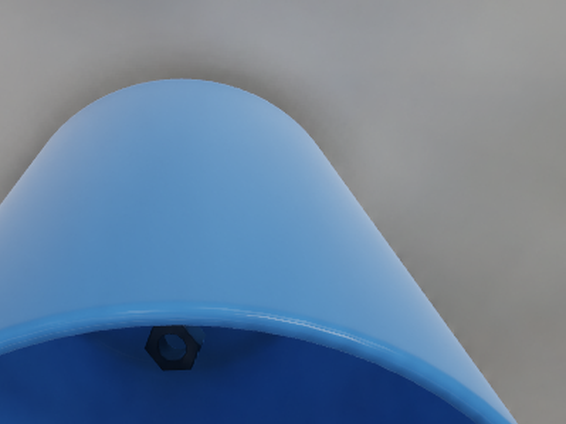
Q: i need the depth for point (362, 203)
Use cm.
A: Somewhere near 14.8 centimeters.
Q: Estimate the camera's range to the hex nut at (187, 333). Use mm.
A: Roughly 138 millimeters.
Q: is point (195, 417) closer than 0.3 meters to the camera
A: yep
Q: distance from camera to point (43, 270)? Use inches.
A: Point (43, 270) sits about 2.6 inches away.
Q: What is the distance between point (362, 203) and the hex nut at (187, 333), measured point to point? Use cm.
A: About 3.5 centimeters, straight-line.
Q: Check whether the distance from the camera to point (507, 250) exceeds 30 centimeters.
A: nope
